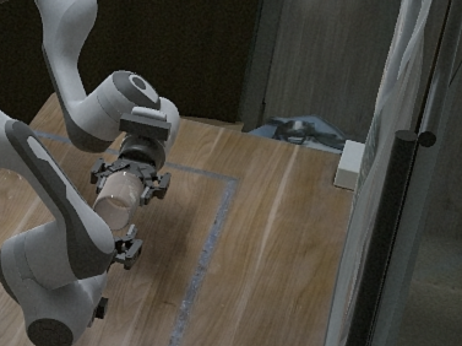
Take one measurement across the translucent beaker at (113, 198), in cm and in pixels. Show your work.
True size ≈ 7.0 cm
Edge pixels: (100, 192), (137, 209)
Size in the image = √((137 − 100)² + (209 − 192)²) = 41 px
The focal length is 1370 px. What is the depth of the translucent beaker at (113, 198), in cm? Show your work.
Distance from the camera = focal length × true size ÷ size in the image = 1370 × 7.0 ÷ 41 = 233.9 cm
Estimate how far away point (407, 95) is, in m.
1.75
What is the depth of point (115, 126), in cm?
257.2
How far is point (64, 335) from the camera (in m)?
2.01
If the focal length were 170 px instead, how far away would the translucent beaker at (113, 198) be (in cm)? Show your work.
Distance from the camera = focal length × true size ÷ size in the image = 170 × 7.0 ÷ 41 = 29.0 cm
